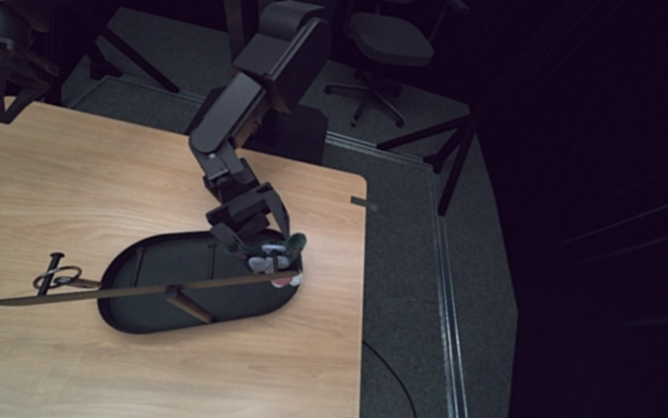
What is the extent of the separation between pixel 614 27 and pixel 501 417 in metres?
1.860

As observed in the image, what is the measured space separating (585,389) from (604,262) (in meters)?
0.467

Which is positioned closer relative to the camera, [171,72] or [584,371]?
[584,371]

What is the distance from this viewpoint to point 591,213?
40.44 inches

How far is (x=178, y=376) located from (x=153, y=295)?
0.126 meters

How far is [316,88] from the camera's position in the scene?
5.855 feet

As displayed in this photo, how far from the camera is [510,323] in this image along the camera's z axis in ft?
3.839

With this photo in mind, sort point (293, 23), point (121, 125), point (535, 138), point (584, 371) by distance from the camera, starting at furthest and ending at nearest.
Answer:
point (535, 138), point (584, 371), point (121, 125), point (293, 23)

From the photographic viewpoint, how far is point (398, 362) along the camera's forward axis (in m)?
0.979

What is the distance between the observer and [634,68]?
3.403 feet

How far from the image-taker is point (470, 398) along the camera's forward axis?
0.970 metres

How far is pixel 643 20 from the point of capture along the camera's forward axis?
1.043 m

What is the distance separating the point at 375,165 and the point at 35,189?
1376mm

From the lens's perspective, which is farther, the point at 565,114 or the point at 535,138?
the point at 535,138

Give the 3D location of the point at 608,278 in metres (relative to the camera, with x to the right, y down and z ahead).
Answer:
(1.062, 0.269, 0.912)

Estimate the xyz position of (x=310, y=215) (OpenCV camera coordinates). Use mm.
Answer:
(-51, 15, 508)

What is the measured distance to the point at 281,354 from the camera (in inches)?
14.73
